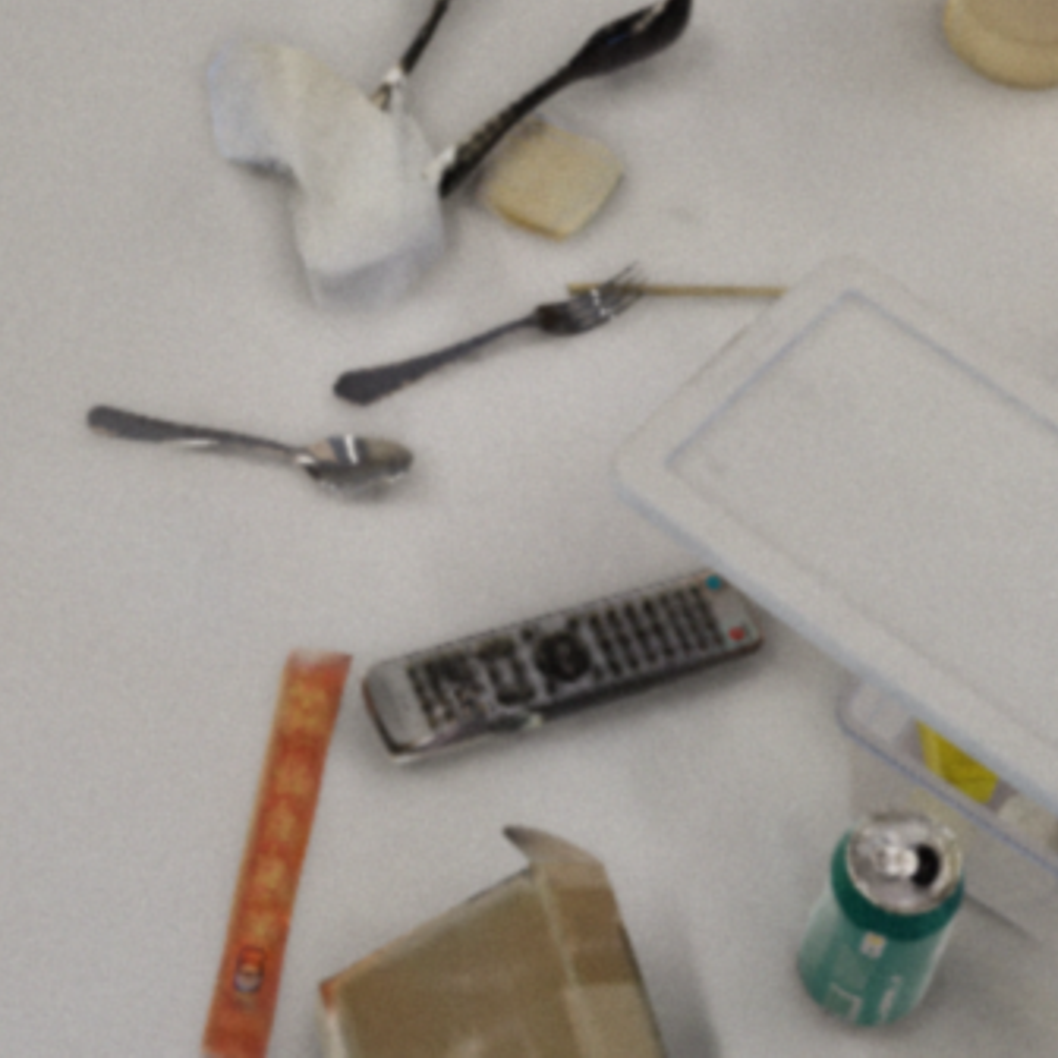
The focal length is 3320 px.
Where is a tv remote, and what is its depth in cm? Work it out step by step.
Pixel: (662, 625)
Edges: (368, 720), (755, 609)
Size in pixels = sqrt((755 - 368)**2 + (720 - 609)**2) = 403 px
Real size ~ 20.7 cm
Depth = focal length * real size / size in pixels = 3320 * 20.7 / 403 = 170.5 cm
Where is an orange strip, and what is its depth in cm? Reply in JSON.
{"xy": [259, 880], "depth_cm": 158.8}
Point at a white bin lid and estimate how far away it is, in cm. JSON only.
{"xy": [1053, 602], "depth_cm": 162.1}
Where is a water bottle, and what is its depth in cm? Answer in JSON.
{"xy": [1015, 17], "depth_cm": 191.8}
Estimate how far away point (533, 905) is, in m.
1.481
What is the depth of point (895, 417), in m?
1.673
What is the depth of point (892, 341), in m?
1.703
